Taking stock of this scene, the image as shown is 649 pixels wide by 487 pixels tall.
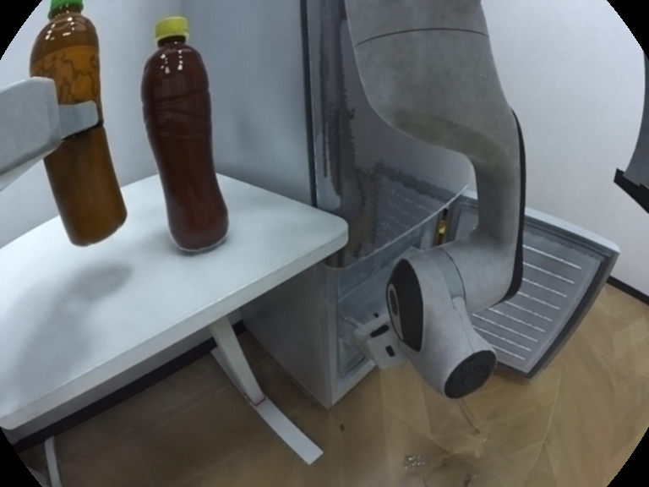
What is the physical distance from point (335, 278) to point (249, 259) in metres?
0.259

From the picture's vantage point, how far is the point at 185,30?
0.143 m

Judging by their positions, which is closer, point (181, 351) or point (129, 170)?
point (129, 170)

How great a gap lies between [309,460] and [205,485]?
0.344 meters

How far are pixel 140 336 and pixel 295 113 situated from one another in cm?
29.8

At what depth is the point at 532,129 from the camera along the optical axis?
3.911 feet

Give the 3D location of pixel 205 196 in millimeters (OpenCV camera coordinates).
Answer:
(-105, -42, 209)

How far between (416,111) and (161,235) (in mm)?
292

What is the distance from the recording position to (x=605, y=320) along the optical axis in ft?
2.616

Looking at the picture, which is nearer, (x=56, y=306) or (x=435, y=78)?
(x=435, y=78)

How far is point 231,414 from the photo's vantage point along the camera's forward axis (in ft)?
2.318

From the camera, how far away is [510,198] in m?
0.203

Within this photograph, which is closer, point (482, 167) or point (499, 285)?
point (482, 167)

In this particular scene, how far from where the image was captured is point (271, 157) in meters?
0.380

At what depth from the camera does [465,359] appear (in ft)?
0.687

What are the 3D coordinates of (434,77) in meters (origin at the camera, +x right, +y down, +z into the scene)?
(0.067, -0.101, 0.123)

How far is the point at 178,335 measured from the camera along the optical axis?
0.155 meters
